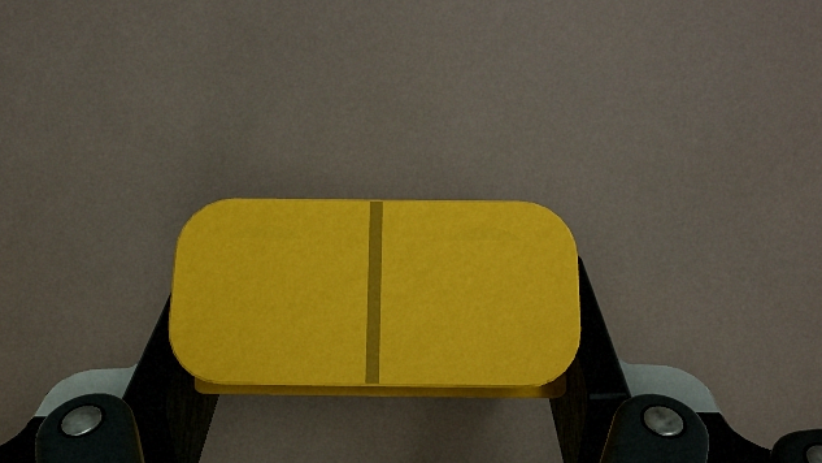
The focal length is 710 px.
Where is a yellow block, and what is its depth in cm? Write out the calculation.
Pixel: (235, 290)
Edge pixels: (171, 296), (578, 300)
Span in pixels = √((578 − 171)² + (300 − 296)²) = 407 px
Actual span ≈ 5.8 cm
Distance from the camera = focal length × actual span ÷ span in pixels = 710 × 5.8 ÷ 407 = 10.1 cm
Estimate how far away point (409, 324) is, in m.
0.099
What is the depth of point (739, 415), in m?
0.160
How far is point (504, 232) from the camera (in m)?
0.102
